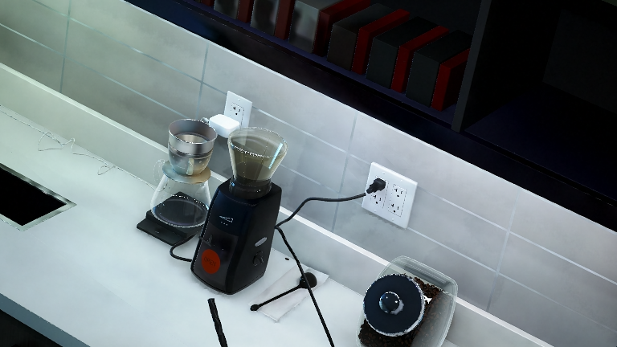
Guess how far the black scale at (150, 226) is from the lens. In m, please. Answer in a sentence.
The estimated depth of the black scale at (150, 226) from the camera is 3.83 metres.
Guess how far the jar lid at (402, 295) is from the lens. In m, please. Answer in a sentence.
From where the picture was taken, the jar lid at (402, 295) is about 3.45 metres away.
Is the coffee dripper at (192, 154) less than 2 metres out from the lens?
Nope
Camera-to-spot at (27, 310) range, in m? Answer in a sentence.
In camera coordinates, the spot at (27, 310) has a depth of 3.50 metres.
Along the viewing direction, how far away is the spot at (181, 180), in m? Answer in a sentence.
The spot at (181, 180) is at a depth of 3.77 metres.
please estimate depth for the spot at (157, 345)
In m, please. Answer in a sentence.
The scene depth at the spot at (157, 345) is 3.47 metres.
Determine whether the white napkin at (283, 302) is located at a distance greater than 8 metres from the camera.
Nope
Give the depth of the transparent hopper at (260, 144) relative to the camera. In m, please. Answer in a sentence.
The depth of the transparent hopper at (260, 144) is 3.53 metres.
